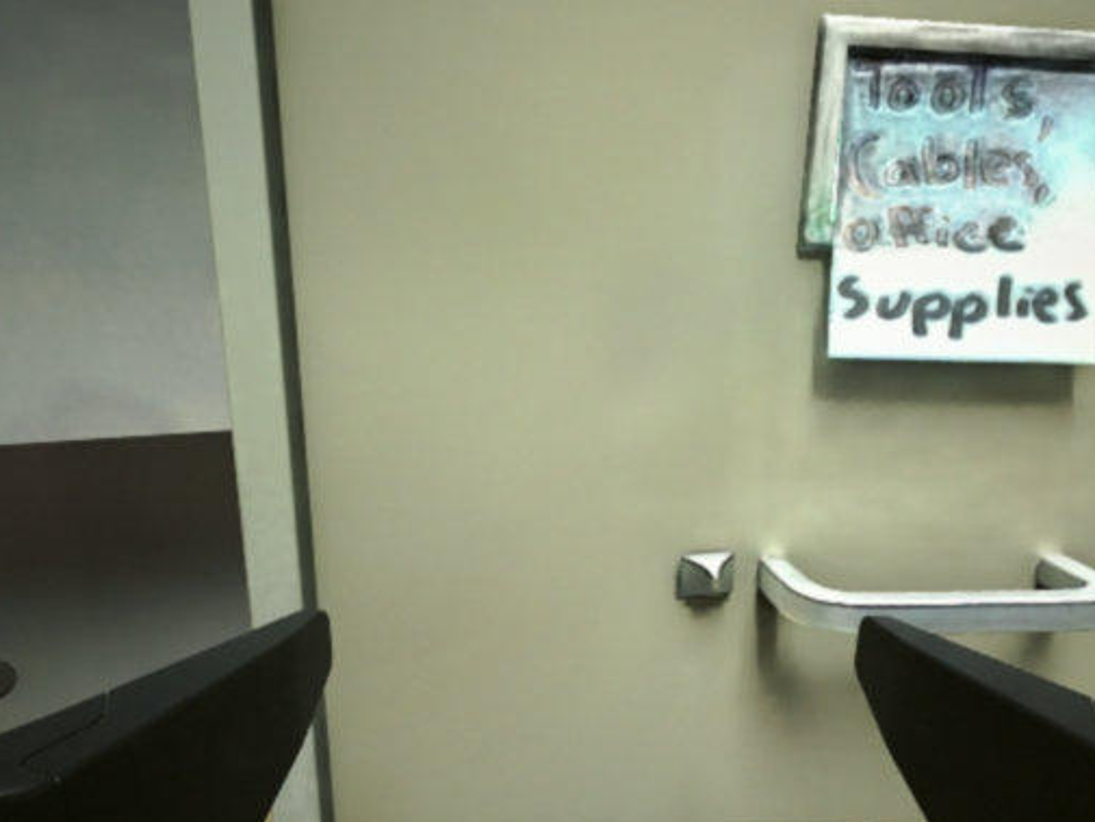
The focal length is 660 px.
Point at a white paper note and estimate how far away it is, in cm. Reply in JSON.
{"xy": [931, 252], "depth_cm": 17.2}
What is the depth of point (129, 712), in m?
0.07
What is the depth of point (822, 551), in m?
0.19
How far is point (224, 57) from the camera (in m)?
0.15
